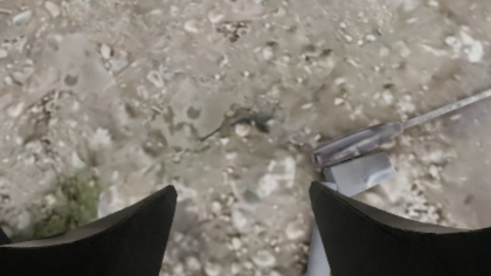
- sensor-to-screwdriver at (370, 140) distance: 10 inches.
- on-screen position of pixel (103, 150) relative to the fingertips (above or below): Above.
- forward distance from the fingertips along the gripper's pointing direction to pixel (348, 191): 2 inches.
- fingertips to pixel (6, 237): 10 inches.
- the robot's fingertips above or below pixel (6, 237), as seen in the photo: Above.
